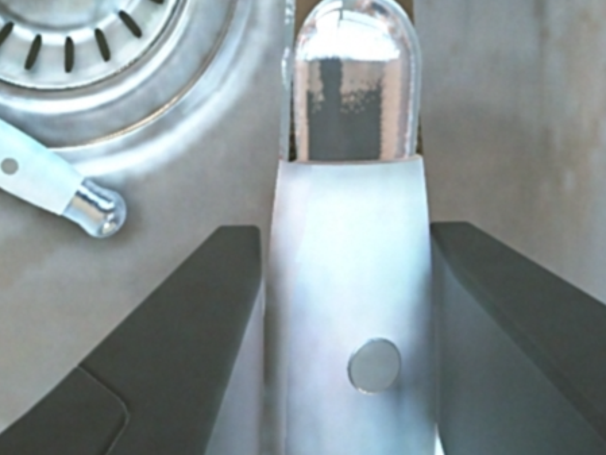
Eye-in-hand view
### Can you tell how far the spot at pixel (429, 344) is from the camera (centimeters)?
10 cm

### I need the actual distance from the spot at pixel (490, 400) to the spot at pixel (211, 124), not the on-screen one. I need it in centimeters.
25 cm

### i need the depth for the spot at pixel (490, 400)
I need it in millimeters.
89 mm

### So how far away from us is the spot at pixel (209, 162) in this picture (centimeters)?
33 cm

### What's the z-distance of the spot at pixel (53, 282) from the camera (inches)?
13 in

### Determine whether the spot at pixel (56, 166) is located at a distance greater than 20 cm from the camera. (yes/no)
Yes

